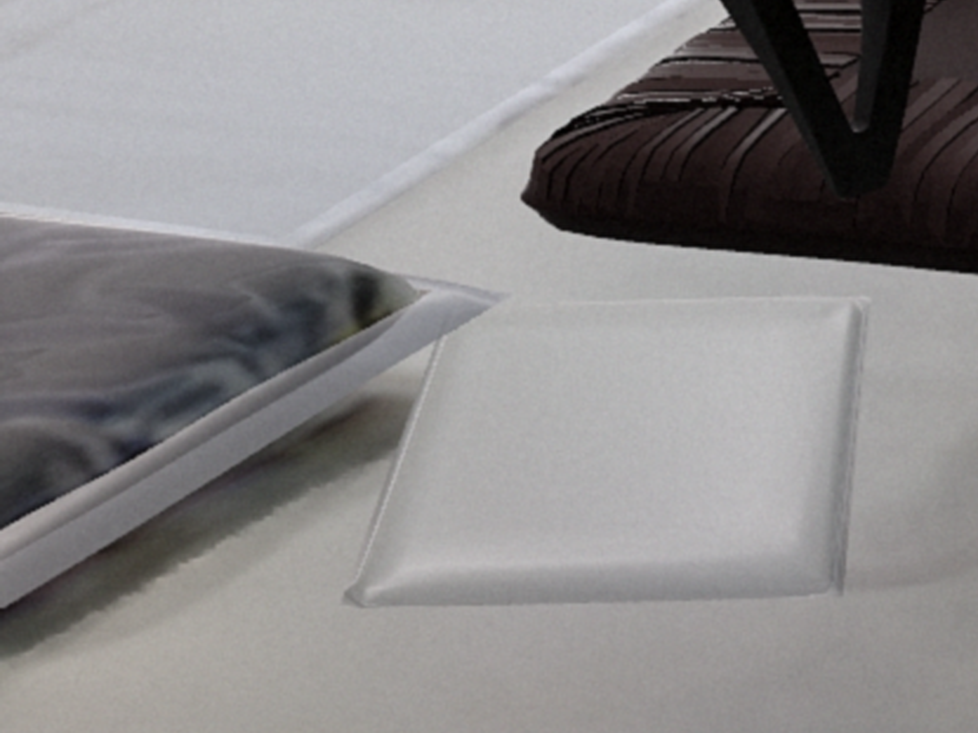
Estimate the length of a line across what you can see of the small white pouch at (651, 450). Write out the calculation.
True size: about 9.9 cm
Endpoints: (393, 456), (857, 446)
Size in pixels = sqrt((857 - 393)^2 + (456 - 446)^2) = 464 px
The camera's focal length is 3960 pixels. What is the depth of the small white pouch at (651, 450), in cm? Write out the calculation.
Distance = focal length * true size / size in pixels = 3960 * 9.9 / 464 = 84.5 cm
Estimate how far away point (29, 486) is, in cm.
80.4
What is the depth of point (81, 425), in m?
0.822
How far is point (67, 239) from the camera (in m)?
0.911
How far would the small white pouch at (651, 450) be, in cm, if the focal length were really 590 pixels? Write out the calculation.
Distance = focal length * true size / size in pixels = 590 * 9.9 / 464 = 12.6 cm
